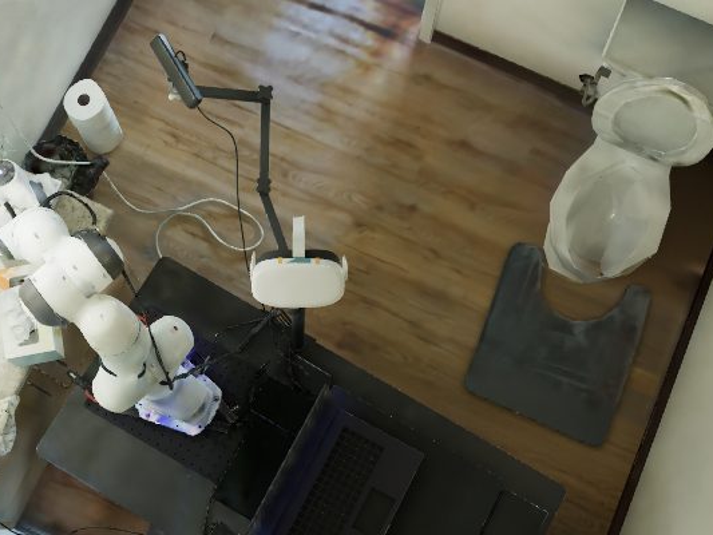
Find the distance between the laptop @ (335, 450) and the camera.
8.4 feet
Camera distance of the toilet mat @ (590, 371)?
11.8 feet
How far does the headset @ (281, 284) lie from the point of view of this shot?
6.7 feet
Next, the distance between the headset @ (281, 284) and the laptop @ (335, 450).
2.2 feet
